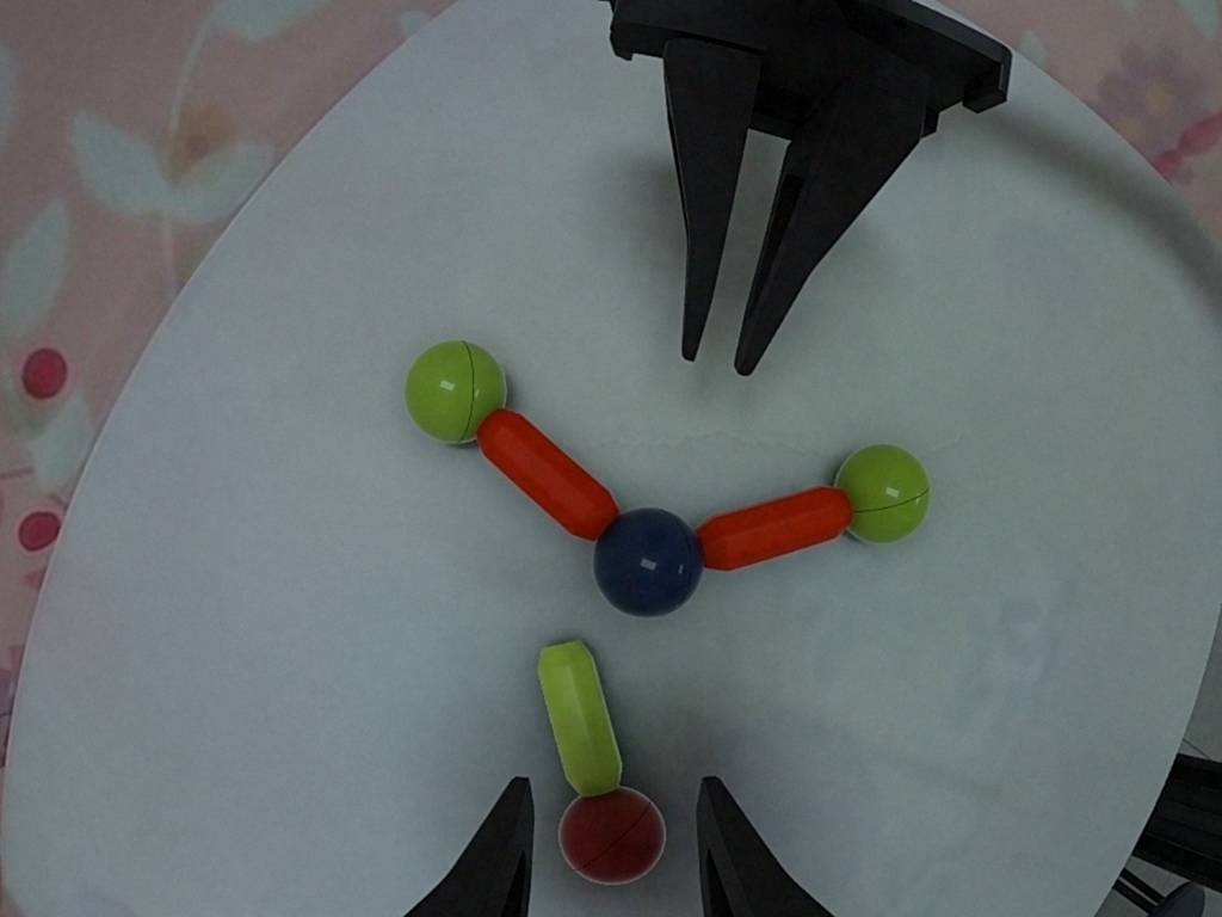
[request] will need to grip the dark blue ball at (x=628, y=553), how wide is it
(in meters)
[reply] 0.033 m
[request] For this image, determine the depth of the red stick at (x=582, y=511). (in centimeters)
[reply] 16.3 cm
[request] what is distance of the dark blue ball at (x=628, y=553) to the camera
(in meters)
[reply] 0.153 m
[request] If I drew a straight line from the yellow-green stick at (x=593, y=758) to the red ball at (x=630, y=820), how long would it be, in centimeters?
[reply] 2.3 cm
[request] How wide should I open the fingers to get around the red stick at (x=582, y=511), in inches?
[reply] 0.7 in
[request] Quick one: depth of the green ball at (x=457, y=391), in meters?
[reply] 0.162 m
